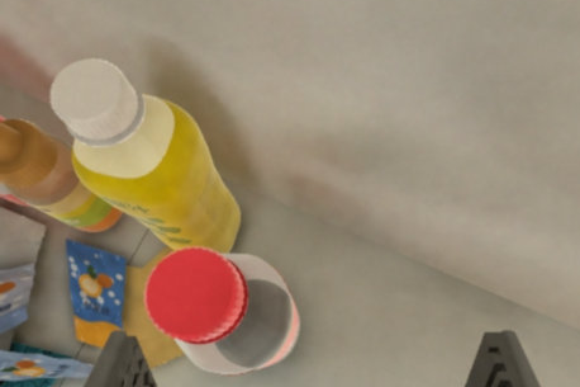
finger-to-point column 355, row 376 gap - 26.0 cm
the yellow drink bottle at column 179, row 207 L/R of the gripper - left
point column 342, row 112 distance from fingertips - 12.8 cm
